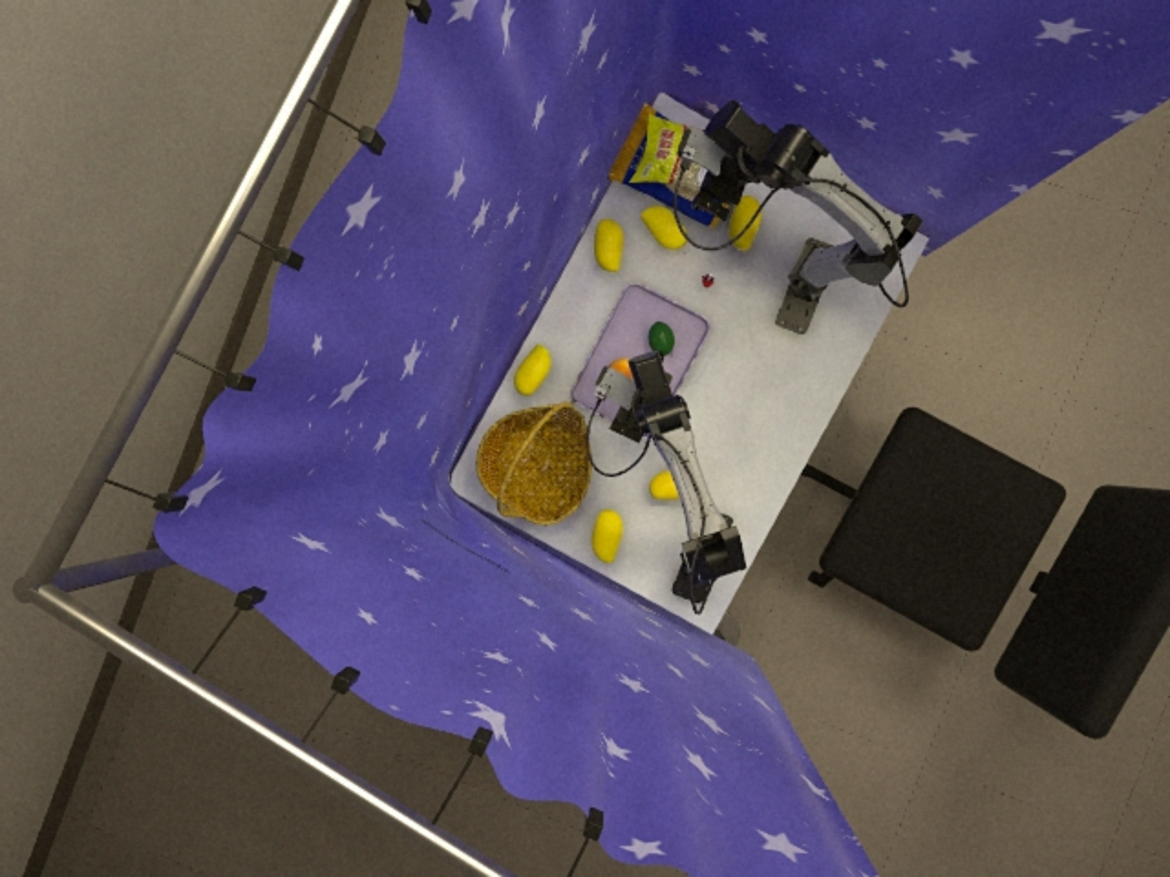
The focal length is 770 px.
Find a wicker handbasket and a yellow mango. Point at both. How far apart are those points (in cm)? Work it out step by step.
Wicker handbasket: pixel (503, 468), depth: about 168.3 cm
Yellow mango: pixel (604, 552), depth: about 162.9 cm
Difference in the image plane: about 28.2 cm
Depth difference = 168.3 - 162.9 = 5.4 cm
Total distance = sqrt(difference in the image plane^2 + depth difference^2) = sqrt(28.2^2 + 5.4^2) = 28.7 cm
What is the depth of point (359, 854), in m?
2.451
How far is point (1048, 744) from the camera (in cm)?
233.6
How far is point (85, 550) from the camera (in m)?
2.129
